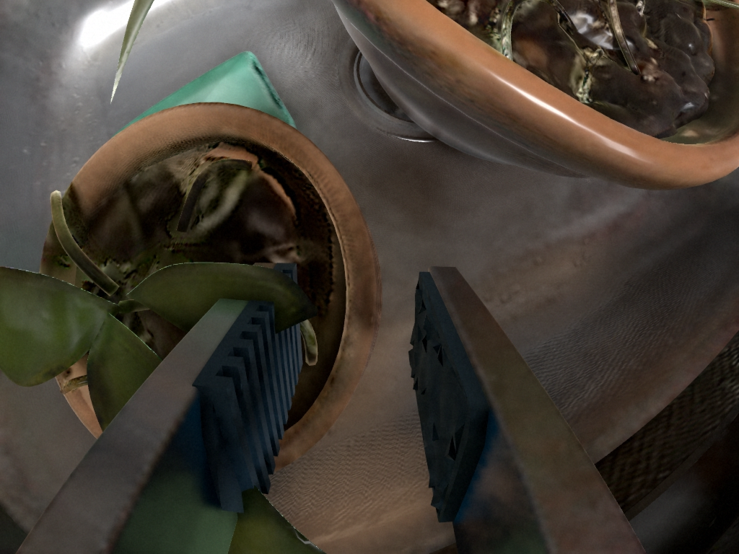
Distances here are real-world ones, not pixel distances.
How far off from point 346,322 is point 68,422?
14.7 centimetres

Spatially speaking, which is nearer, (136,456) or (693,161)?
(136,456)

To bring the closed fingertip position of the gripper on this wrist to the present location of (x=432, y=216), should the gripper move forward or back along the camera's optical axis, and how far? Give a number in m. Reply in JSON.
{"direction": "forward", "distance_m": 0.103}

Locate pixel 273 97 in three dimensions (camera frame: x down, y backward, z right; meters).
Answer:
(-0.080, -0.142, -0.043)

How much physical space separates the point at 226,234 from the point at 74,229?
2.02 inches

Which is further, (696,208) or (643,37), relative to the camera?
(696,208)

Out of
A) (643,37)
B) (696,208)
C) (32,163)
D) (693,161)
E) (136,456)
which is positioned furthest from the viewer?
(696,208)

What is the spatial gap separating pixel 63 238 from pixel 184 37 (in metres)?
0.191

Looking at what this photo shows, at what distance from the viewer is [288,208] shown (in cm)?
9.3

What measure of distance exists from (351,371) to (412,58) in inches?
2.94

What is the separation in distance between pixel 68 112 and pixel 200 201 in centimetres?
19.1

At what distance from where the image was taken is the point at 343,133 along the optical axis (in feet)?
0.587

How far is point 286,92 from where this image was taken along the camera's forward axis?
17.8 centimetres

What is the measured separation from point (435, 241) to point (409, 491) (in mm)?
120

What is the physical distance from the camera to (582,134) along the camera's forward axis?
0.069 meters

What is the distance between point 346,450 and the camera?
12.7 centimetres

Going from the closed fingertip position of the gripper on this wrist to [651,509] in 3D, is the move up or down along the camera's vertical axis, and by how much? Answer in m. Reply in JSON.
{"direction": "down", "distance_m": 0.038}

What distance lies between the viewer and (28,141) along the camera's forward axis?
136 mm

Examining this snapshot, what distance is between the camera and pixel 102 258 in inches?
3.46

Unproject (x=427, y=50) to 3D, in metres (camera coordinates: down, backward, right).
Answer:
(-0.051, -0.069, 0.013)

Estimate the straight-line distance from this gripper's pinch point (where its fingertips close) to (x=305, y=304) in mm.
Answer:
23

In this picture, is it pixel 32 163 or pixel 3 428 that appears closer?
pixel 3 428

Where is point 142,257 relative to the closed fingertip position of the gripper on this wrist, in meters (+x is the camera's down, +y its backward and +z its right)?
(-0.014, -0.015, -0.063)

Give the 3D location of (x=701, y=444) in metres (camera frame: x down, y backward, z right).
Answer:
(0.036, -0.047, 0.071)

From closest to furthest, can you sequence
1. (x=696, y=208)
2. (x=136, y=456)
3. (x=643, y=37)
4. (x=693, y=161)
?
(x=136, y=456)
(x=693, y=161)
(x=643, y=37)
(x=696, y=208)

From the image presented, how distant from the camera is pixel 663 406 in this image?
0.069m

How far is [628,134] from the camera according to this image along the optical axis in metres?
0.068
